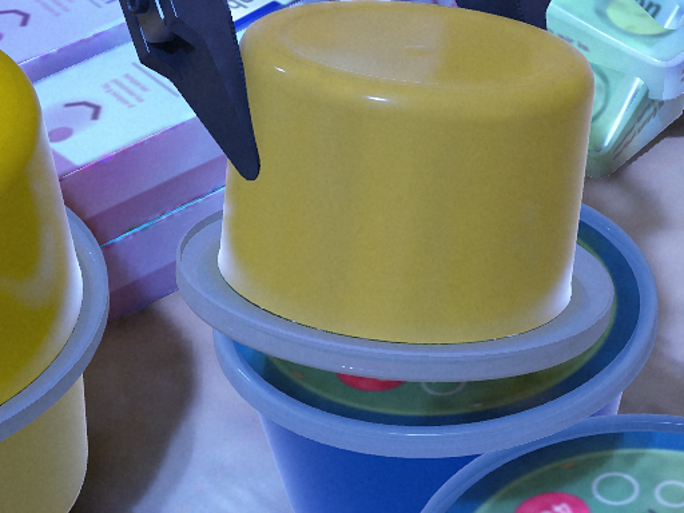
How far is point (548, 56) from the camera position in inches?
17.94

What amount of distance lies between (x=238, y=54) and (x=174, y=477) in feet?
0.572

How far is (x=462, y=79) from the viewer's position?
43.5 centimetres

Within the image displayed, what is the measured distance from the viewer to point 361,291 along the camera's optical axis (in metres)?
0.435

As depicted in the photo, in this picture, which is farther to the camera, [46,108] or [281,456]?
[46,108]

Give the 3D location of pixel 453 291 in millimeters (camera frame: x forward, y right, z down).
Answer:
(436, 23, 7)

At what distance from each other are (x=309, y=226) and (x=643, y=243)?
0.242m

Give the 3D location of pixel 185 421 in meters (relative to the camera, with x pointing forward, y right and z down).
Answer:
(0.600, -0.045, 0.047)

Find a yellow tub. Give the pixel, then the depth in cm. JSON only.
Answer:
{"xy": [369, 110], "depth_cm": 42.2}

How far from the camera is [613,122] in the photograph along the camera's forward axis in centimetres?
67.6

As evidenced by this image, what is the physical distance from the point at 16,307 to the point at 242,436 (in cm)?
11.3

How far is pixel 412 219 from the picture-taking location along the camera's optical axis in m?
0.428

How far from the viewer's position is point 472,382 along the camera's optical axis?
0.511 meters

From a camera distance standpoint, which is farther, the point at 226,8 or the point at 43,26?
the point at 43,26

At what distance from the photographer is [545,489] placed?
1.604 ft

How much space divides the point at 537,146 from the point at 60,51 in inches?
9.65

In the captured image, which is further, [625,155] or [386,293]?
[625,155]

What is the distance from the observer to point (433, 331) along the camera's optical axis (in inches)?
17.24
